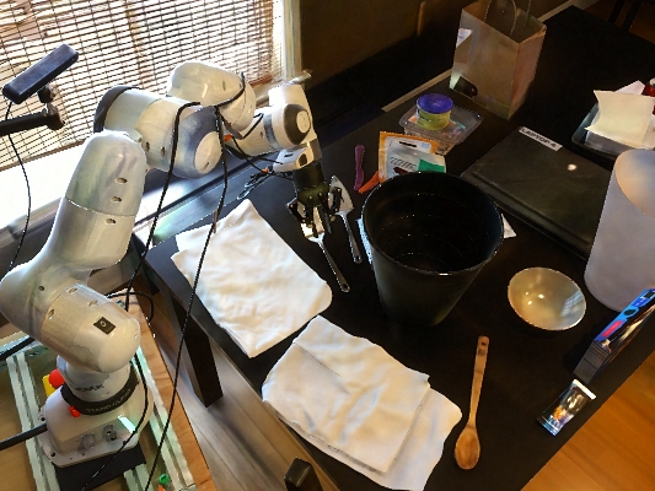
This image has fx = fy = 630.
The distance between the camera and the white towel at (266,291) comes out to 1.45 m.
From where the picture was taken, pixel (607,408) is about 2.10 m away.
The black bin at (420,216) has a depth from the camera of 1.40 m.
As far as I can tell, the brown paper bag at (513,36) is 1.79 m from the camera.
The distance between the lens and the round food container at (433,102) is 1.70 m.
Pixel (171,203) sits 2.05 m from the camera.
